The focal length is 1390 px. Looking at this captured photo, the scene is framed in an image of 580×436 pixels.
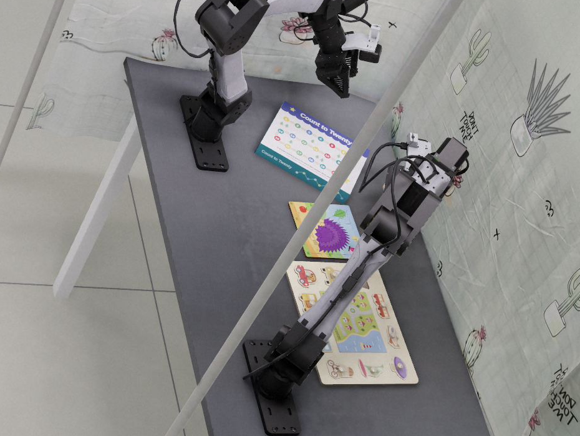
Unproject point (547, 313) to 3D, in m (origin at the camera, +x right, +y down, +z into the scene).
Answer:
(0.475, 0.175, 2.562)

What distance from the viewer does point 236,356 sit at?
2.542 meters

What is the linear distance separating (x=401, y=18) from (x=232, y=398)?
1003 mm

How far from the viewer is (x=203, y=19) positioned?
256.8 centimetres

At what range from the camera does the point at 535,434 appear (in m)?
2.517

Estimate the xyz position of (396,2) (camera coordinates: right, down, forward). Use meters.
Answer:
(0.231, -0.464, 2.999)

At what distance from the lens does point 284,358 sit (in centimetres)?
247.4

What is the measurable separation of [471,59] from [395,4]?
0.791 ft

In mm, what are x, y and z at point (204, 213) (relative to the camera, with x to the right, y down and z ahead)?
(-168, -8, 2743)

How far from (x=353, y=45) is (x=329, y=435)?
2.601 ft

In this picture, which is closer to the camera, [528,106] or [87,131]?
[528,106]

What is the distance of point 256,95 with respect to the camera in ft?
9.961

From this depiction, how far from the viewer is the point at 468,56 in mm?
2876

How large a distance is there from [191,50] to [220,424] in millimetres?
897

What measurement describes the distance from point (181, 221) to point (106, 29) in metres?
0.455

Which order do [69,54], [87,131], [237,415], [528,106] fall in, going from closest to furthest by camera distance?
[237,415]
[528,106]
[69,54]
[87,131]

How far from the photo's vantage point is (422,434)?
8.542 feet

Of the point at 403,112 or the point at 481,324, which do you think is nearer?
the point at 481,324

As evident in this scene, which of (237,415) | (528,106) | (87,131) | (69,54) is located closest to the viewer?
(237,415)

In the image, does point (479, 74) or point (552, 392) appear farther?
point (479, 74)

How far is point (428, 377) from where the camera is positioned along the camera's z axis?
270.3 cm

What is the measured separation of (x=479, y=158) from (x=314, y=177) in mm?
350

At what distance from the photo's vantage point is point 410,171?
2.688 m
